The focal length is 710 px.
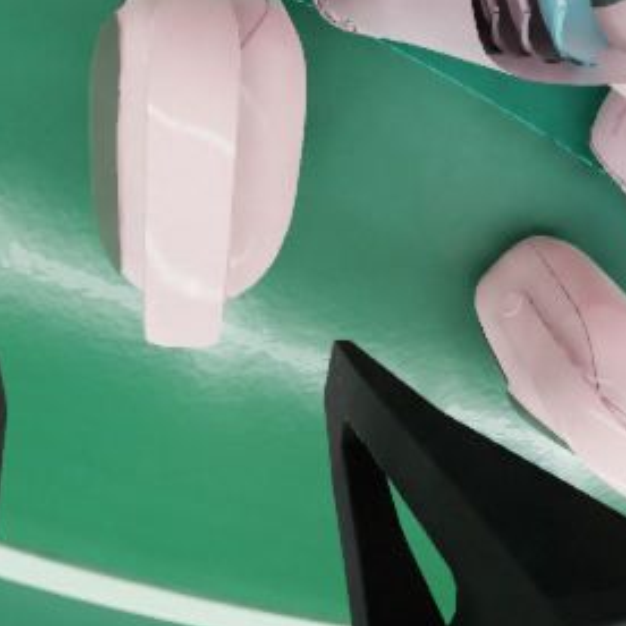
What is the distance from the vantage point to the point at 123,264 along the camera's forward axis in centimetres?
22.3

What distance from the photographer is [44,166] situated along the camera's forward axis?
285 millimetres

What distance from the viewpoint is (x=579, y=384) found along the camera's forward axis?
264 mm

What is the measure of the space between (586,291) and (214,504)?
0.851ft

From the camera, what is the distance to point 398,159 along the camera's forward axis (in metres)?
0.31

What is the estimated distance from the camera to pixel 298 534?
46.1 centimetres

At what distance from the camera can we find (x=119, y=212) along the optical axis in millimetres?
211

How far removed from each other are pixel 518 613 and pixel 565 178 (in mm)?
300

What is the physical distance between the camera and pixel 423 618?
10.4cm

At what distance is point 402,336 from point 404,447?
28.2 cm

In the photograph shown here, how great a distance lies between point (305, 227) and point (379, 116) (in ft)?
0.20

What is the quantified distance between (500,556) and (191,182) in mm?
125

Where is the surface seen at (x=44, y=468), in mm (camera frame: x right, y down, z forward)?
(-158, 95, 395)

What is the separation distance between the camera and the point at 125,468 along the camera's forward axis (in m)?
0.40

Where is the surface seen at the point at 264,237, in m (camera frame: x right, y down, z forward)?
(-0.015, -0.023, 0.219)

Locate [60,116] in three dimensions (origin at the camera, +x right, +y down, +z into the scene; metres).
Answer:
(-0.103, -0.082, 0.273)

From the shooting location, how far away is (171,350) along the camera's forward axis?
354mm
